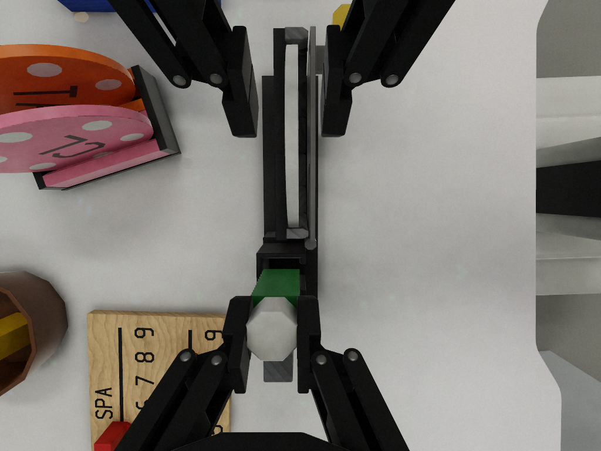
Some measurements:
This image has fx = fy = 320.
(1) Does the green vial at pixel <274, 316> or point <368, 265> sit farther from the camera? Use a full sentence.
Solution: Comparing the green vial at pixel <274, 316> with point <368, 265>, the object at greater depth is point <368, 265>.
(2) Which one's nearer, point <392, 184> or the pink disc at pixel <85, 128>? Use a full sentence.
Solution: Between point <392, 184> and the pink disc at pixel <85, 128>, the lens is nearest to the pink disc at pixel <85, 128>.
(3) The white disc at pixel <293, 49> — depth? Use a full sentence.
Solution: From where the picture was taken, the white disc at pixel <293, 49> is about 0.158m away.
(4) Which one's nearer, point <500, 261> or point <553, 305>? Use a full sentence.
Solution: Comparing point <500, 261> and point <553, 305>, the smaller distance from the camera belongs to point <500, 261>.
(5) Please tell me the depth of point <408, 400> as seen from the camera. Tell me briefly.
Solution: From the lens, point <408, 400> is about 0.283m away.
